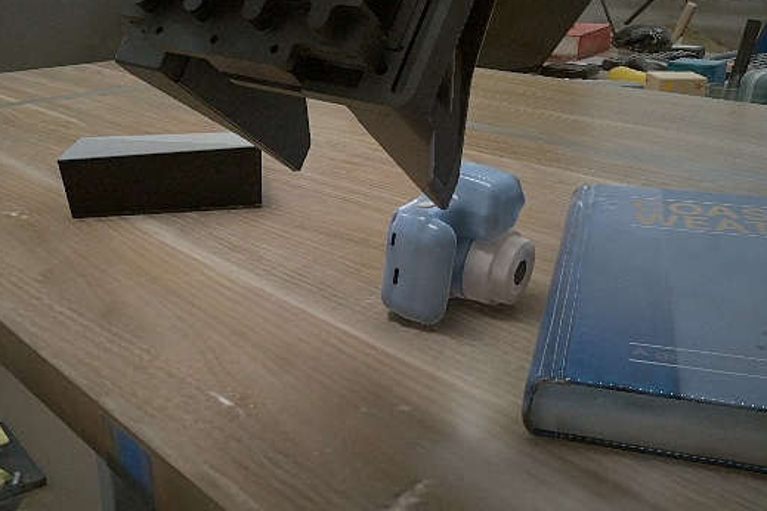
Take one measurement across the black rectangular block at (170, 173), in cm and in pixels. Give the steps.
Actual span ≈ 11.9 cm
Edge pixels: (62, 179), (261, 169)
Span in pixels = sqrt((261 - 62)^2 + (179 - 169)^2) = 199 px
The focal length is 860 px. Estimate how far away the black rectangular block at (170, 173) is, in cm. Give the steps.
Depth = focal length * actual span / span in pixels = 860 * 11.9 / 199 = 51.4 cm
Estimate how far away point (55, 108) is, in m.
0.85
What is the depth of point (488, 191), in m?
0.36
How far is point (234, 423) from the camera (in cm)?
30.0
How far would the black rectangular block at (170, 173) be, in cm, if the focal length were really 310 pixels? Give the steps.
Depth = focal length * actual span / span in pixels = 310 * 11.9 / 199 = 18.5 cm
